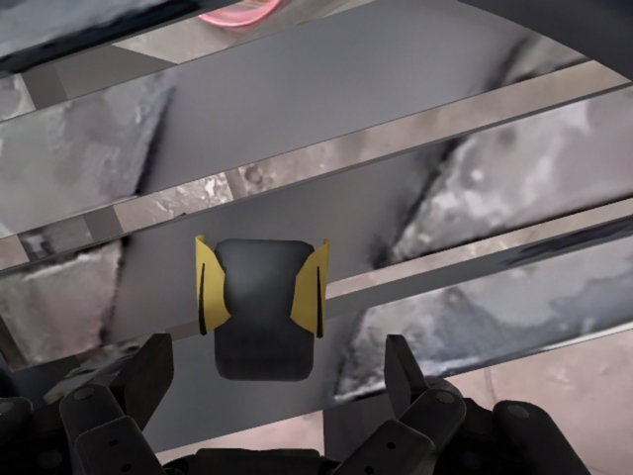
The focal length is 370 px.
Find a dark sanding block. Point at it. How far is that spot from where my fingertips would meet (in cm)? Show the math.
Where the fingertips would meet: pixel (281, 340), depth ≈ 16.5 cm
Dark sanding block: pixel (276, 277), depth ≈ 17.6 cm
Ahead = object depth − fingertip depth = 17.6 − 16.5 = 1.1 cm
Right of the fingertips ≈ -0.4 cm
Down from the fingertips ≈ -2.6 cm
Straight-line distance = √(ahead² + right² + down²) = √(1.1² + (-0.4)² + (-2.6)²) = 2.9 cm
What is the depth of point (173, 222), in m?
0.18
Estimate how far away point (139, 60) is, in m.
0.40
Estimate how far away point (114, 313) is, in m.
0.20
